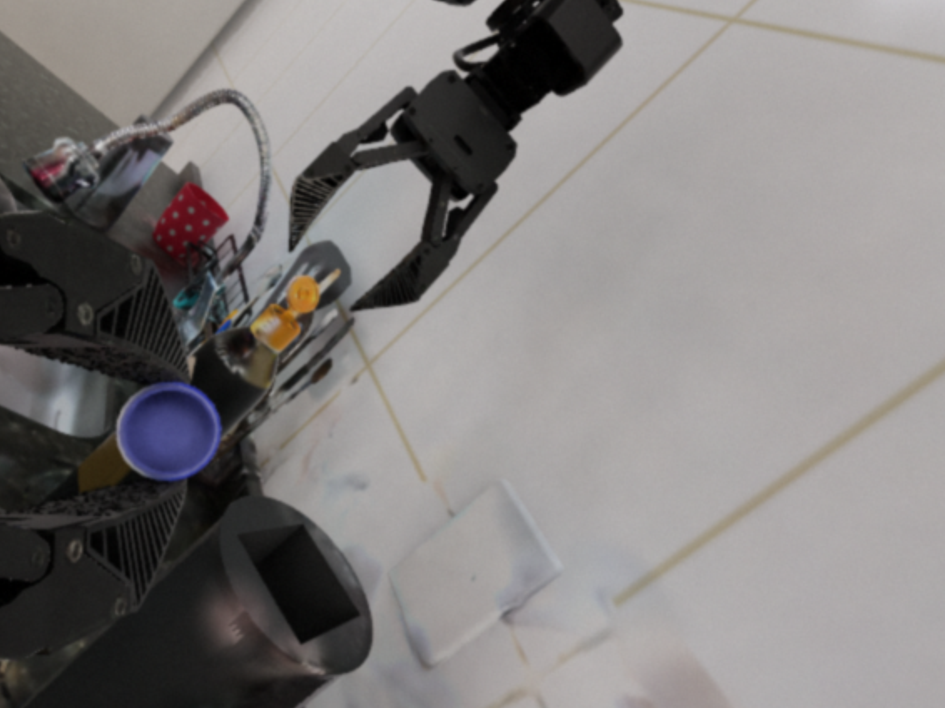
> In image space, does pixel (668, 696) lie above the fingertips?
no
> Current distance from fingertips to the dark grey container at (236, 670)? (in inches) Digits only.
5.2
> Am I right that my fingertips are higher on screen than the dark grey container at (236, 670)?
yes
